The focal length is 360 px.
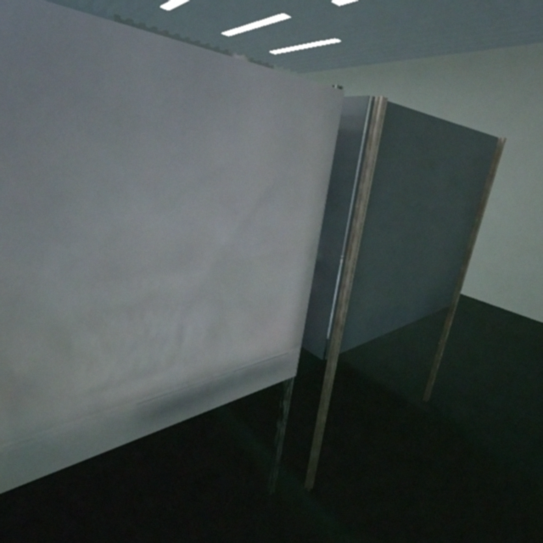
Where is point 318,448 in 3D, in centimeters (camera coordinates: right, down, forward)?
(21.3, 79.9, 161.7)

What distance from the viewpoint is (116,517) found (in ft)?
4.820

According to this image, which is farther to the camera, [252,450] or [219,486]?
[252,450]

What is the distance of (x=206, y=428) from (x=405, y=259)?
1.385m

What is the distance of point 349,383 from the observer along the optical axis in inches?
99.91

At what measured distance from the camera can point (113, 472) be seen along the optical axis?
5.456 feet

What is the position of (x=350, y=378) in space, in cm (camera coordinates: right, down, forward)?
(57.3, 77.6, 258.9)

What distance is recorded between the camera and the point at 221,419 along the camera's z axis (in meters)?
2.060

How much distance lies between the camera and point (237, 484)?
5.497 feet

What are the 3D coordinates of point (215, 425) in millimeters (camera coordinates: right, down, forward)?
(-312, 865, 2012)

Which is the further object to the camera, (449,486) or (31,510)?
(449,486)

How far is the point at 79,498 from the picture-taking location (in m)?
1.526

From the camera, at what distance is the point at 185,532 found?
1.441 metres

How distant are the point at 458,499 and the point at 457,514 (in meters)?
0.092

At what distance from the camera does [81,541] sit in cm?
136.6

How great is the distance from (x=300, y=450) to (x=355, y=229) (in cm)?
127.5

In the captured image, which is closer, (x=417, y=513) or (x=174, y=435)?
(x=417, y=513)

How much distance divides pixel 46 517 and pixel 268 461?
3.173 ft

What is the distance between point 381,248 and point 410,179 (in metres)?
0.303

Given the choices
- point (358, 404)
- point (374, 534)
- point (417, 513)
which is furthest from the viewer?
point (358, 404)

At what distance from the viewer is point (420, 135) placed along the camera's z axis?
141.8cm

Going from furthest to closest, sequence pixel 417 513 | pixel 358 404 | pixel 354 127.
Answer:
pixel 358 404 > pixel 417 513 > pixel 354 127

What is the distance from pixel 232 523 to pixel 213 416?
25.44 inches
